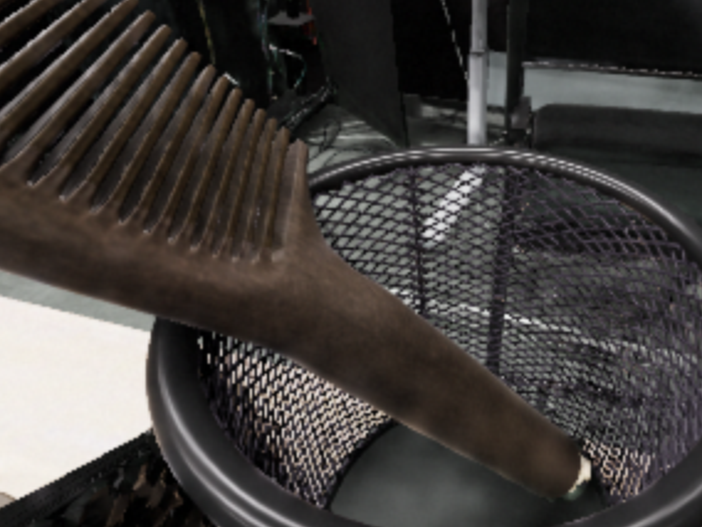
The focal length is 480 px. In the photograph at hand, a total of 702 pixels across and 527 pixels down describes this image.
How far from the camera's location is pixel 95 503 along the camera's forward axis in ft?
0.247

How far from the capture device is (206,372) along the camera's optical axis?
0.075 meters

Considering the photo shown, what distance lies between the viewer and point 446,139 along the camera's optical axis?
1.676 metres

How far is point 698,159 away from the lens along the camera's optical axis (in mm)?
601

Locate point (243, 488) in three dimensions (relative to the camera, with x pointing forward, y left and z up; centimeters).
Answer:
(5.4, 0.8, -2.2)

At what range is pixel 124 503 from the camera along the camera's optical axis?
0.256ft

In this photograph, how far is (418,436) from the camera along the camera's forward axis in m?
0.159

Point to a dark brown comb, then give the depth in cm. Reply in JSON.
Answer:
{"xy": [203, 246], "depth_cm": 6.8}

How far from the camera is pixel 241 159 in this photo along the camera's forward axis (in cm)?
8.5

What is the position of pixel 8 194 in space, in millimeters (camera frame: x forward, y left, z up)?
(53, 27, 6)

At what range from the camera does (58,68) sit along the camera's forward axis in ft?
0.214
